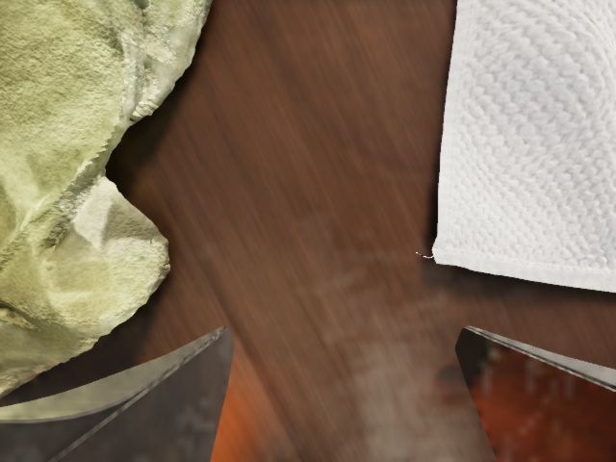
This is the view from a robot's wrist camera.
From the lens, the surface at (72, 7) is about 165 mm away.
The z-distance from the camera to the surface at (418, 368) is 208 mm.
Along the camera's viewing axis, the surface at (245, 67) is 191 mm out.
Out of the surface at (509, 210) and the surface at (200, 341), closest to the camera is the surface at (200, 341).
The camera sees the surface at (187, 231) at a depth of 210 mm.
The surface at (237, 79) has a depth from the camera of 192 mm.
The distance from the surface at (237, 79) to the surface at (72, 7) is 72 mm.
